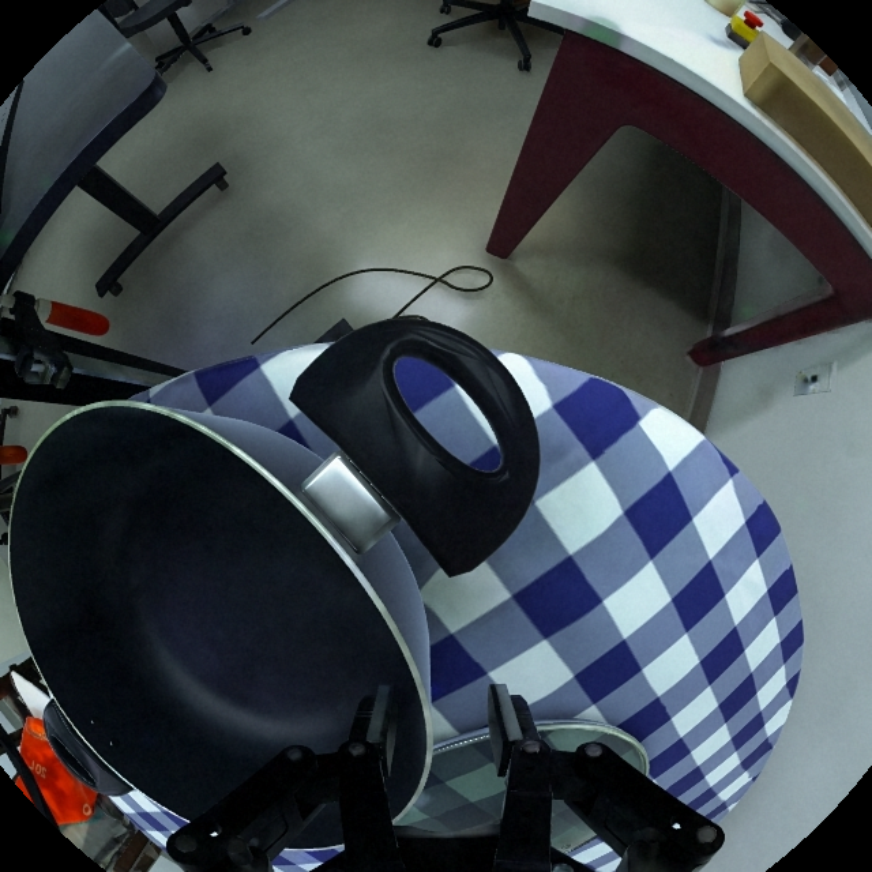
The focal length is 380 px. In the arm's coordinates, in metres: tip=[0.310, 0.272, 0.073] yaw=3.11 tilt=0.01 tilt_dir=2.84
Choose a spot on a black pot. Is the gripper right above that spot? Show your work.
Black pot: pixel (266, 575)
Where the gripper would land: (439, 620)
Offset right in the image ≈ -0.106 m
Offset up in the image ≈ 0.026 m
Image right, in the arm's axes = (cos(yaw), sin(yaw)) = (cos(3.11), sin(3.11)) = (-1.000, 0.032)
Image up, in the arm's axes = (-sin(yaw), cos(yaw)) = (-0.032, -1.000)
Move = offset right × image right + offset up × image up = -0.106 × (-1.000, 0.032) + 0.026 × (-0.032, -1.000) = (0.105, -0.029) m
Goal = tip + move = (0.310, 0.272) + (0.105, -0.029) = (0.415, 0.243) m
Distance to move = √(0.105² + (-0.029)²) = 0.109 m
Lined up (within 0.02 m)? 0.109 ≥ 0.02, so no
